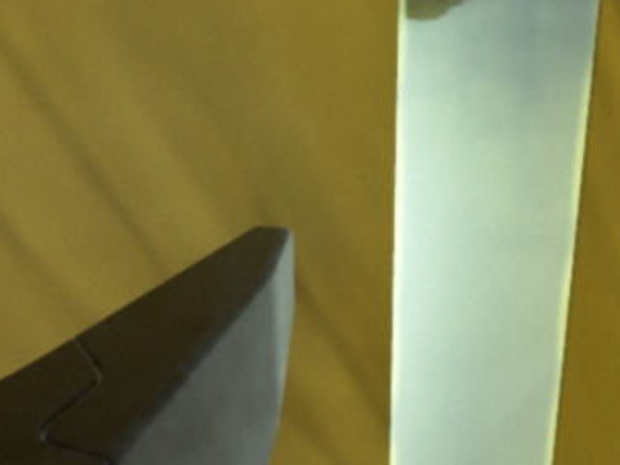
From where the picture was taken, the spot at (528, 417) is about 16.1 cm away.
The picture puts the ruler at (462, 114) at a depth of 13.8 cm.
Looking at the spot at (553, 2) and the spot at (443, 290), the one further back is the spot at (443, 290).
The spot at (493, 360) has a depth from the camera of 15.6 cm.
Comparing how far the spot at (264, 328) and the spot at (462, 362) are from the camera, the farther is the spot at (462, 362).
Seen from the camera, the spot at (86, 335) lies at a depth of 7.8 cm.
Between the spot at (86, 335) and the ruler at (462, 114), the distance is 7.5 cm.
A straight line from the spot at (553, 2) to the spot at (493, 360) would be 5.7 cm long.
